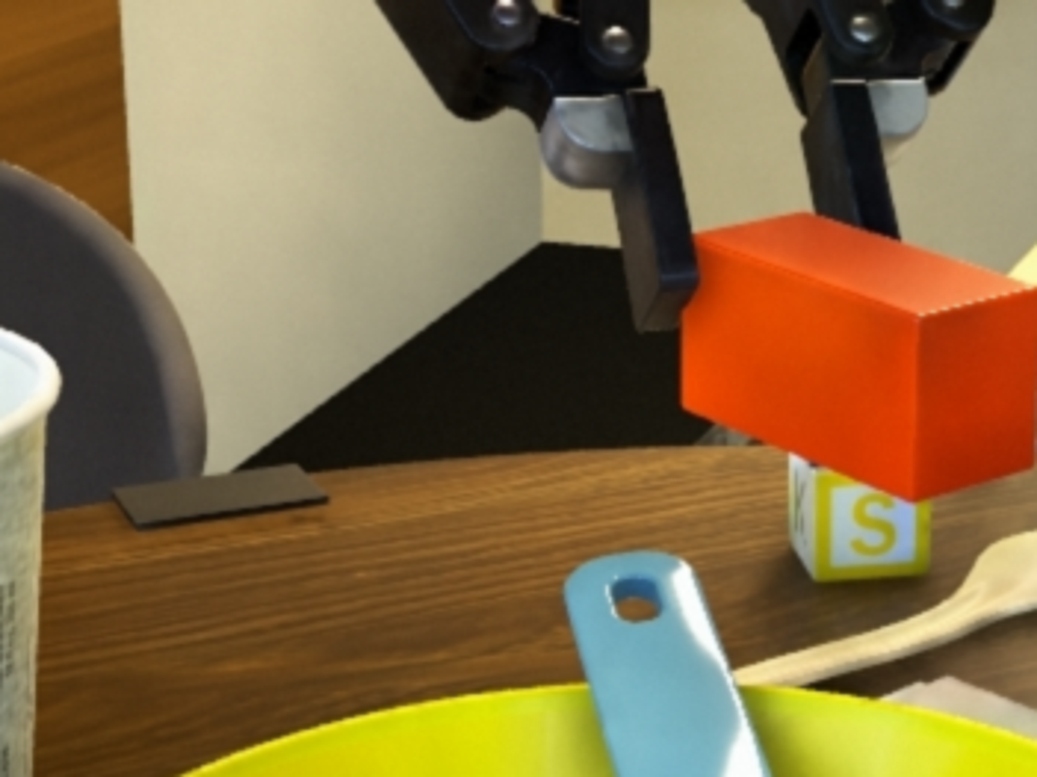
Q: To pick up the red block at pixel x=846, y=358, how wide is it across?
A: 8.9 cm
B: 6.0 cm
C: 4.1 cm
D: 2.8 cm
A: C
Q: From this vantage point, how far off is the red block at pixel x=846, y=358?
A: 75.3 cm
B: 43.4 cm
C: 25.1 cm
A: B
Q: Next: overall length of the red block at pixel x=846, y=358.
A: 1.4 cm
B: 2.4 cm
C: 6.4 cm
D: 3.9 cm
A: C
